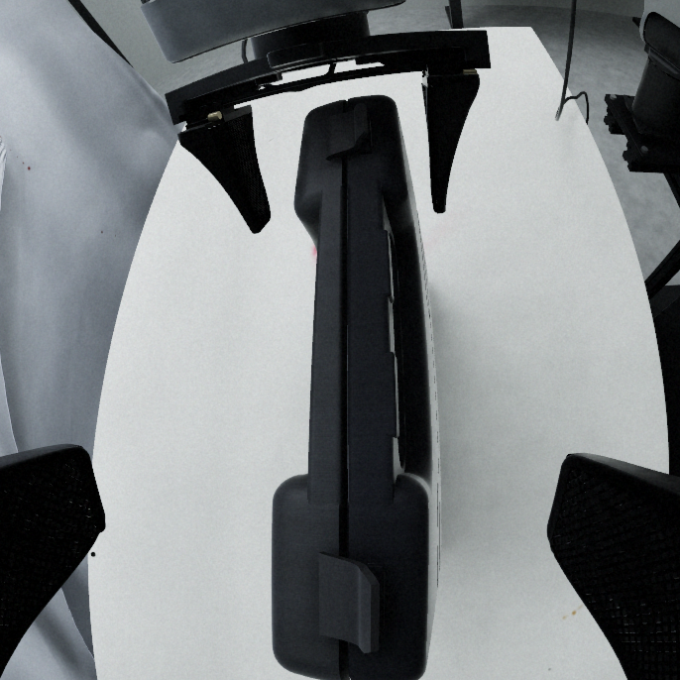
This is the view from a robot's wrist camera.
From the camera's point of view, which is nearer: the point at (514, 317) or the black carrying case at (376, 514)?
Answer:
The black carrying case at (376, 514) is in front.
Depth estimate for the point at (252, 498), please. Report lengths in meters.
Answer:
Estimated at 0.348 m.
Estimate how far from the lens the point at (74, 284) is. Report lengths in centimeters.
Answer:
68.0 cm, roughly.
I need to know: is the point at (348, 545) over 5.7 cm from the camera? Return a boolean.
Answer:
True
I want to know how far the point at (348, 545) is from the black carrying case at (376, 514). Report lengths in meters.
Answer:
Somewhere around 0.014 m.
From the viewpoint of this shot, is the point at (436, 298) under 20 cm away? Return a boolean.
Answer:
False
